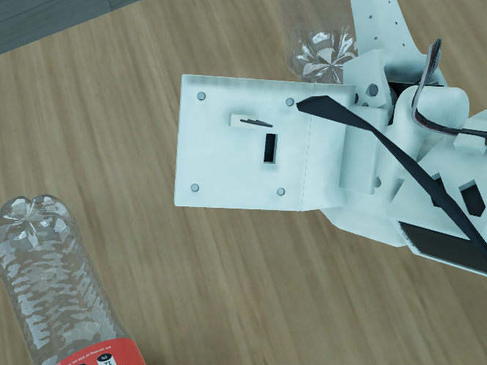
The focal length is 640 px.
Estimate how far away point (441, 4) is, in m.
0.486
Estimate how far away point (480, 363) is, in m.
0.373
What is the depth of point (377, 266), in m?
0.412
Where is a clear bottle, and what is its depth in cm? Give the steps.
Pixel: (56, 310)
Edges: (20, 333), (107, 292)
Span in pixels = sqrt((107 - 20)^2 + (333 - 292)^2) = 96 px
Physical span: about 5.8 cm
Distance from the camera = focal length * physical span / span in pixels = 640 * 5.8 / 96 = 38.7 cm
